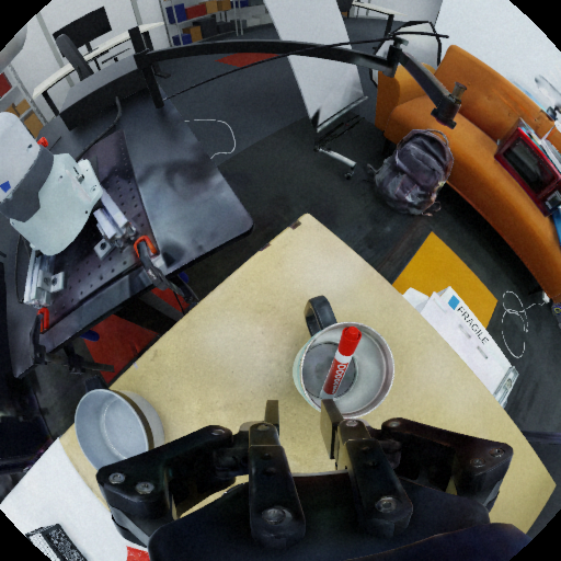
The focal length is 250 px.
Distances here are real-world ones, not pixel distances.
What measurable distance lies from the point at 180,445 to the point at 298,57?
63.15 inches

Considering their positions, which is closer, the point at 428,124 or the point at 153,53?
the point at 153,53

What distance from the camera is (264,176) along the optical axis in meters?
1.351

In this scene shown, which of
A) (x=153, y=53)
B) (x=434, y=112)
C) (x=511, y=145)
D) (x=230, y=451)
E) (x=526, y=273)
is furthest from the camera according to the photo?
(x=526, y=273)

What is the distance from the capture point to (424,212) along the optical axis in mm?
1279

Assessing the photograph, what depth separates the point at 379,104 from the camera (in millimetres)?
1121

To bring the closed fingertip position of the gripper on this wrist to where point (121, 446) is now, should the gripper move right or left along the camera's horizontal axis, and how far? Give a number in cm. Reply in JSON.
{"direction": "left", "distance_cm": 24.6}

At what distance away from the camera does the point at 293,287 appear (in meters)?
0.347

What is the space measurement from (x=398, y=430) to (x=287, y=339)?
0.245 metres

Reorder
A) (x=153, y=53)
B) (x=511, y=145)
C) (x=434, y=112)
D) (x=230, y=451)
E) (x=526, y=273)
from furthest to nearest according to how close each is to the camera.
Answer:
(x=526, y=273) → (x=511, y=145) → (x=153, y=53) → (x=434, y=112) → (x=230, y=451)

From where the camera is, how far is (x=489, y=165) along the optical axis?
90.8 cm

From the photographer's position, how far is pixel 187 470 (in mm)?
65

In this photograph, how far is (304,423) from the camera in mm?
282

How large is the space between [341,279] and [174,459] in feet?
1.048

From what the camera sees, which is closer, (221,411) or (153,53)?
(221,411)

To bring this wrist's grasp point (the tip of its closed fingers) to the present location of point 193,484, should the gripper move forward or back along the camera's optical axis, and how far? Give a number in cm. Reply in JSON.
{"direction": "back", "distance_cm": 7.1}

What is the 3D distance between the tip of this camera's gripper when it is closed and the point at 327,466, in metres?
0.211

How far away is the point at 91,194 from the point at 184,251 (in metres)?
0.209

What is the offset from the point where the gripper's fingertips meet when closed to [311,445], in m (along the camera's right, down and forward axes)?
(0.029, 0.132, 0.135)

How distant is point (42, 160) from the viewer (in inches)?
7.99

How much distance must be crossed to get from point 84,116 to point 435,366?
3.839 feet

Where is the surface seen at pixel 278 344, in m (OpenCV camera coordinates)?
(-0.002, 0.084, 0.319)

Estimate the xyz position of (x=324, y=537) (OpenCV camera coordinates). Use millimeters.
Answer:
(10, 57, 33)

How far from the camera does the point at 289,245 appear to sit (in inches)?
14.57

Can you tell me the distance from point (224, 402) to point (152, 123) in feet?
2.170

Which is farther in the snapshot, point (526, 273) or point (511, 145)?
point (526, 273)

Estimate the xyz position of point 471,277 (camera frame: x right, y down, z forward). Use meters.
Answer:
(1.089, -0.016, 1.130)
